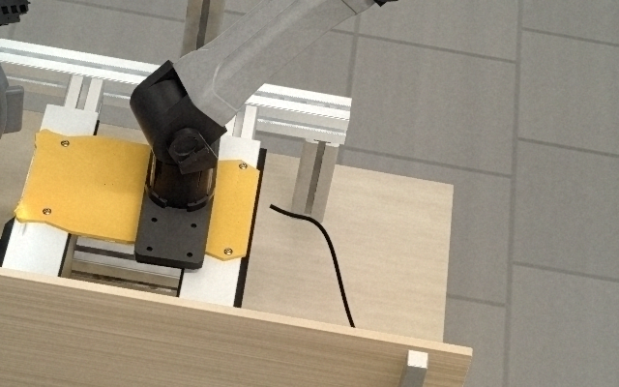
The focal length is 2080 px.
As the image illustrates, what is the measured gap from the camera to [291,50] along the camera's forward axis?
199.9cm

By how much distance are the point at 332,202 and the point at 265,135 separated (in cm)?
114.2

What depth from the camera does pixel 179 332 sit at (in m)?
1.917

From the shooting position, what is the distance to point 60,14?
147.61 inches

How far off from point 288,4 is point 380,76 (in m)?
1.791

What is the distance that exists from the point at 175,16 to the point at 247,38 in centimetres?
182.5

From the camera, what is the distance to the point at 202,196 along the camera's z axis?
209.5 centimetres

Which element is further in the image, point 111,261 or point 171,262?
point 111,261

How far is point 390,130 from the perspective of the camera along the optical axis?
366.3 centimetres

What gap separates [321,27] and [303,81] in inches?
68.01

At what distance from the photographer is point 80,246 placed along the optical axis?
2.313 m

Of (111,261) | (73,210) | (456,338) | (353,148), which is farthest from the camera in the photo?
(353,148)

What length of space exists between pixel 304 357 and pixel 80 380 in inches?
8.73

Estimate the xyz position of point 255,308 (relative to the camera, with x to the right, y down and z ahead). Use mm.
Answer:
(-60, 129, 2341)

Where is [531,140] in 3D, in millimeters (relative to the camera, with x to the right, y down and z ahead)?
(395, -94, 3697)

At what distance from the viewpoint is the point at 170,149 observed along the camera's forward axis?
2.004 meters

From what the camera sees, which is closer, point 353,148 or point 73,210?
point 73,210

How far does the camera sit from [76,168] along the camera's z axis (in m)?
2.133

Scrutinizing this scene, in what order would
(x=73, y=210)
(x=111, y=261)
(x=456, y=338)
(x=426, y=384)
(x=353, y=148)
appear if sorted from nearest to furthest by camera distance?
(x=426, y=384) → (x=73, y=210) → (x=111, y=261) → (x=456, y=338) → (x=353, y=148)

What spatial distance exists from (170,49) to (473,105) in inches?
21.79

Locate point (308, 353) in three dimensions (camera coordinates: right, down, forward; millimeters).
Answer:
(-1, 148, 1920)

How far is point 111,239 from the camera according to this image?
6.807 feet
